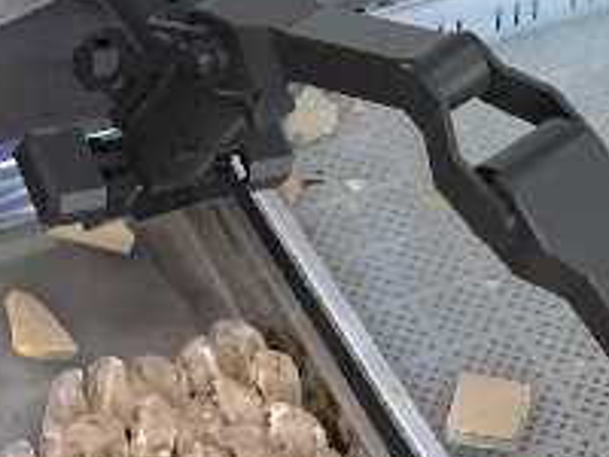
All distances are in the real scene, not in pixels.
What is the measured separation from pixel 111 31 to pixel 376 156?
0.292 m

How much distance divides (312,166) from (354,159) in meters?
0.031

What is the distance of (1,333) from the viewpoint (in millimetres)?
2236

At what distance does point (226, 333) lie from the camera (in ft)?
7.195

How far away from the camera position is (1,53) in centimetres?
244.4

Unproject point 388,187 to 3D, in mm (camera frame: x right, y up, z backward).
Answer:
(60, 29, -2335)

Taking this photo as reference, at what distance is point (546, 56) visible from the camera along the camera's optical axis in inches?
95.84

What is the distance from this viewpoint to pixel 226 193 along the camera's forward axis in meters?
2.170

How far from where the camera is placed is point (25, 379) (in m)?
2.206

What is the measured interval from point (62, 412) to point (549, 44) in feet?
1.715

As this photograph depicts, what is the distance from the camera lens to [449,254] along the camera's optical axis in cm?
228.8

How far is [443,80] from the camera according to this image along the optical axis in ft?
6.032

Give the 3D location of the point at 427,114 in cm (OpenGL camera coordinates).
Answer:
(6.9, 6.4, -184.7)

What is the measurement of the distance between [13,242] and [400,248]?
0.886ft

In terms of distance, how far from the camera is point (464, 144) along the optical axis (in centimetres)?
236.7

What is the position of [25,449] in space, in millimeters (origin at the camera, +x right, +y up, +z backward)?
(-179, -142, -2117)
